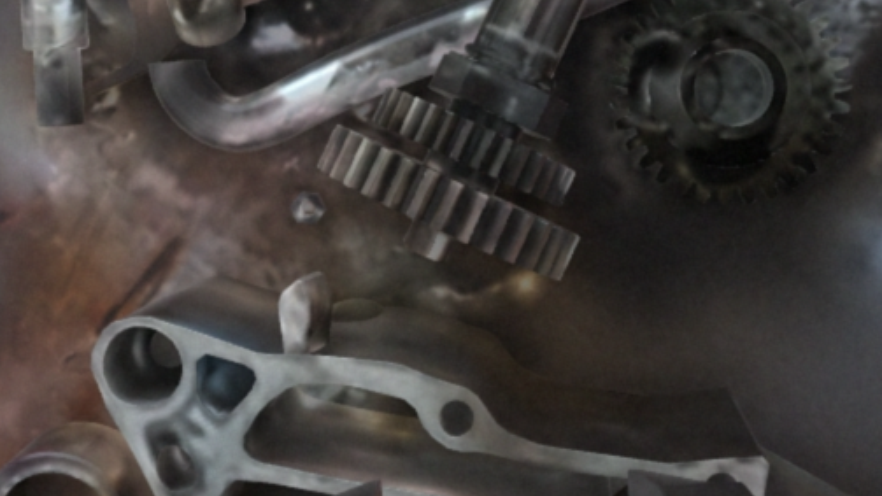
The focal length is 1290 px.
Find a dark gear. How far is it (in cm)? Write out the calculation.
Location: (665, 86)
Opposite edges: (652, 9), (814, 171)
Apparent size = √((814 − 652)² + (171 − 9)²) = 229 px
Actual size ≈ 5.5 cm
Distance = focal length × actual size / apparent size = 1290 × 5.5 / 229 = 31.0 cm
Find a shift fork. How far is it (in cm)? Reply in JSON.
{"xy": [213, 6], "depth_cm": 31.1}
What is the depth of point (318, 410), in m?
0.32
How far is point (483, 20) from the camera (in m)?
0.31
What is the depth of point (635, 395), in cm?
32.2
